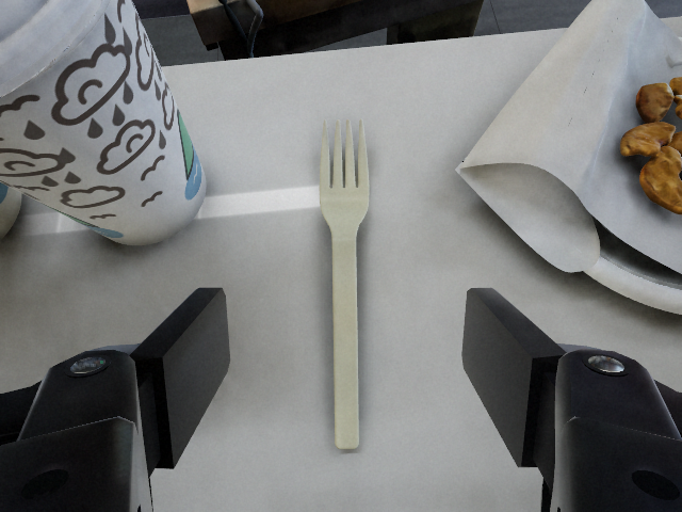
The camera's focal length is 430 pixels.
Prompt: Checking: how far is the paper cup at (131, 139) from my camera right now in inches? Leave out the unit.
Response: 6

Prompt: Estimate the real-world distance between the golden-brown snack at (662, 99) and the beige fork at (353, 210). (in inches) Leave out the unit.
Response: 6

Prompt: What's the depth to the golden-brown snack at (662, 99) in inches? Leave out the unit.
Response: 8

